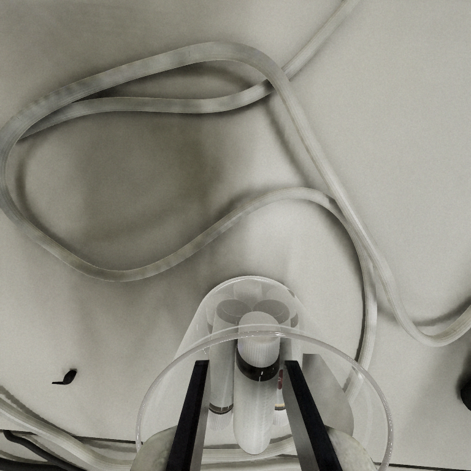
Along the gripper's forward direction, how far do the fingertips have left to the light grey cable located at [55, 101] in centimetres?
approximately 4.6 cm
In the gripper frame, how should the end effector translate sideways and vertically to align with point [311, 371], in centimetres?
right 5.3 cm; down 3.7 cm
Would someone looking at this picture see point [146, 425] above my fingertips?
no
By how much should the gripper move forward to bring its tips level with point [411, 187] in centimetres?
approximately 5.5 cm
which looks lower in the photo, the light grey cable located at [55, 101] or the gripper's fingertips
the gripper's fingertips
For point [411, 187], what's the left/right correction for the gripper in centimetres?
right 13.0 cm
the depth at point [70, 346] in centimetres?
approximately 15.2 cm
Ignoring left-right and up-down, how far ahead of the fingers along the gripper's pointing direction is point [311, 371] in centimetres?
approximately 3.2 cm
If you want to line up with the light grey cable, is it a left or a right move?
left
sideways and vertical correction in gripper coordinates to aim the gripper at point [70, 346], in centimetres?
left 16.1 cm; down 4.2 cm
